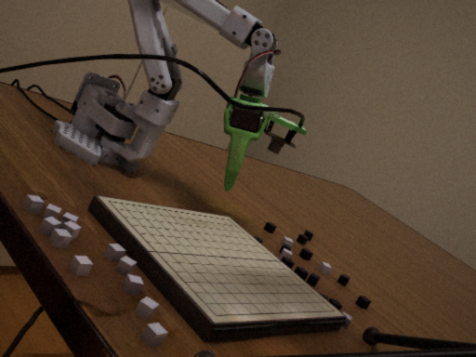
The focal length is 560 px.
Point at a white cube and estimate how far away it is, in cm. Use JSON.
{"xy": [124, 265], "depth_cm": 43.4}
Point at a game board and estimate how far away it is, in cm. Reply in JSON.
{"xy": [244, 280], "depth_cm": 50.0}
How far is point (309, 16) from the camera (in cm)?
241.9
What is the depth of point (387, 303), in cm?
69.4
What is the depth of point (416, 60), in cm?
206.4
